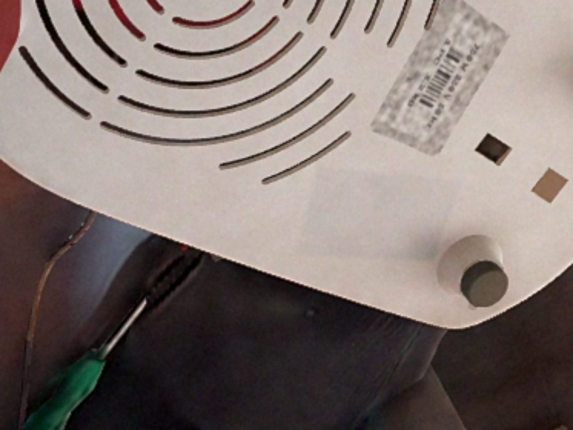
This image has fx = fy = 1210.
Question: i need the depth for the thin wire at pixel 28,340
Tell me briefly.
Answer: Around 454 mm.

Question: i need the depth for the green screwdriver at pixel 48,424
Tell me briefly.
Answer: Around 469 mm.

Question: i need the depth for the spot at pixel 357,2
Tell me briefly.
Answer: Around 381 mm.

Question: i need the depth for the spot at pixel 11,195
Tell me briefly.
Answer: Around 418 mm.

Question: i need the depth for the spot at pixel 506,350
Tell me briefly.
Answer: Around 541 mm.

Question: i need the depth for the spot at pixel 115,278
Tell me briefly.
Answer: Around 452 mm.

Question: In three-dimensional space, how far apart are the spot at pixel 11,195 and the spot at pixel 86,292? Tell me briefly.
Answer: My estimate is 53 mm.

